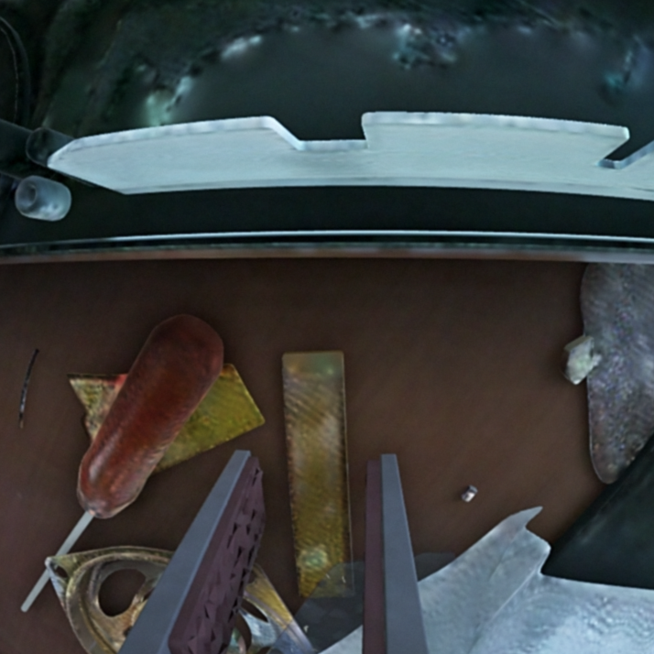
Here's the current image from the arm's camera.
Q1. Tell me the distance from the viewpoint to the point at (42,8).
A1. roughly 0.090 meters

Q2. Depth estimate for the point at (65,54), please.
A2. roughly 0.091 meters

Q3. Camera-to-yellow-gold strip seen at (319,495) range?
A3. roughly 0.115 meters

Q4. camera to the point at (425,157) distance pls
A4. roughly 0.062 meters

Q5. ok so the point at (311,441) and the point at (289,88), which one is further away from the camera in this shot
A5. the point at (311,441)

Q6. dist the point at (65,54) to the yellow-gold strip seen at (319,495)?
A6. roughly 0.126 meters

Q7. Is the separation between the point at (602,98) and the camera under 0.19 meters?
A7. yes

